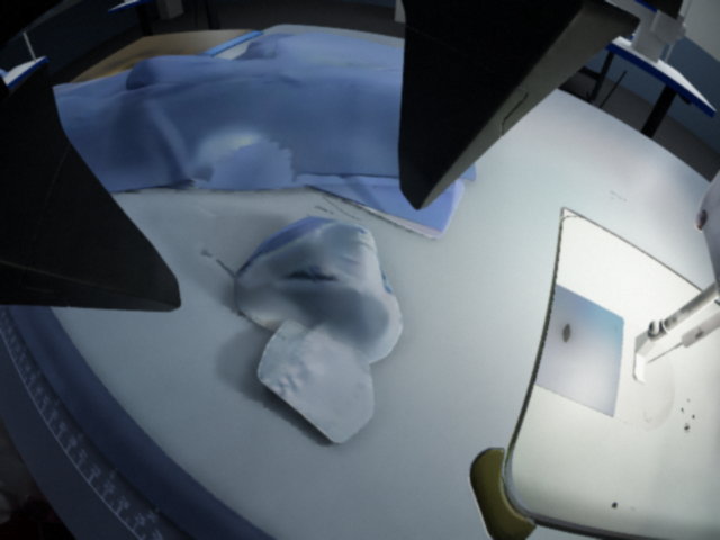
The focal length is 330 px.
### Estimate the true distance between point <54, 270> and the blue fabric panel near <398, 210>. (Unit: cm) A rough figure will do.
15 centimeters

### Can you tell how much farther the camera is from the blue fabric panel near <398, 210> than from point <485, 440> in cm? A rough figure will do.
6 centimeters

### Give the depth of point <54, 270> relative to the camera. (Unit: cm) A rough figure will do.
4 centimeters

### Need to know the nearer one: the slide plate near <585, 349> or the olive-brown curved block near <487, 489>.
The olive-brown curved block

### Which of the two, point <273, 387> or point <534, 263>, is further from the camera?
Point <534, 263>

